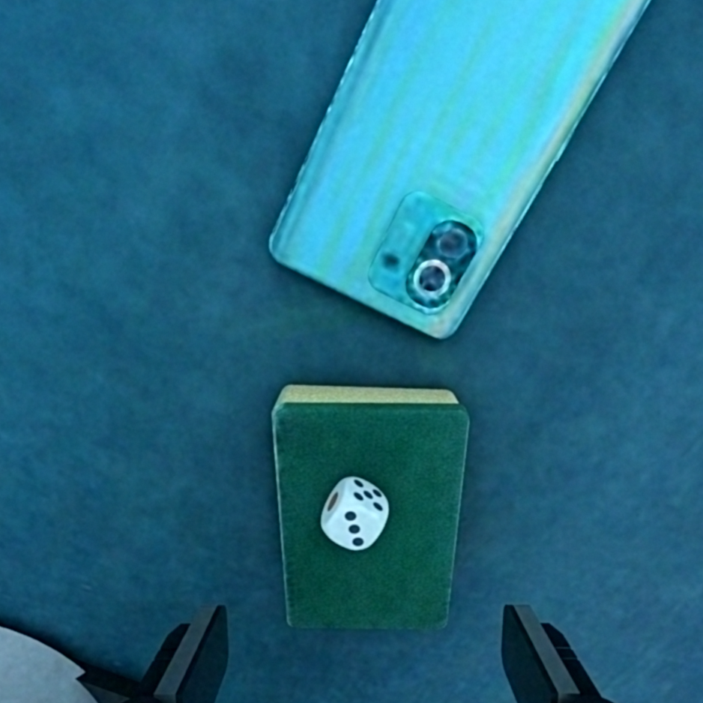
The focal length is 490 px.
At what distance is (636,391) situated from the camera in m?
0.188

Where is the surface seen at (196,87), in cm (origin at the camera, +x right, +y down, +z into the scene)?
(-4.8, -8.0, 15.9)

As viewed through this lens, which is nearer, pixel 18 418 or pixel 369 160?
pixel 369 160

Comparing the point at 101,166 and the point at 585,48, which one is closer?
the point at 585,48

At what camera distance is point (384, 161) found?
0.156 metres

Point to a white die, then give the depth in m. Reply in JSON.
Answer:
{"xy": [357, 513], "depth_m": 0.154}

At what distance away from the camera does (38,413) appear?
0.640ft

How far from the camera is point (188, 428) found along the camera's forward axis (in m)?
0.196

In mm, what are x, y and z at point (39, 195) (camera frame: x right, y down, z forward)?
(-104, -51, 170)

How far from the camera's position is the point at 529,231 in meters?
0.170

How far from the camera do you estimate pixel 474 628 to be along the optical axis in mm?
229

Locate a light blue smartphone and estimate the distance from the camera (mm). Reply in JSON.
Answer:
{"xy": [502, 66], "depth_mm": 148}

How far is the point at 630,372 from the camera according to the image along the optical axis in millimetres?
186

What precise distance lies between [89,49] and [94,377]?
10.8cm

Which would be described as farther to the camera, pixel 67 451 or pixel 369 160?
pixel 67 451

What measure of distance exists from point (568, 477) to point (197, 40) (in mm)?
205

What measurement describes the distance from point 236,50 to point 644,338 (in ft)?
0.555

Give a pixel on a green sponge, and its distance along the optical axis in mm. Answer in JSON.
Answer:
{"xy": [415, 438], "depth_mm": 165}

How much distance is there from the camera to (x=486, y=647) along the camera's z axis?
23.3 cm

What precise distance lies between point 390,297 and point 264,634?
0.593 ft
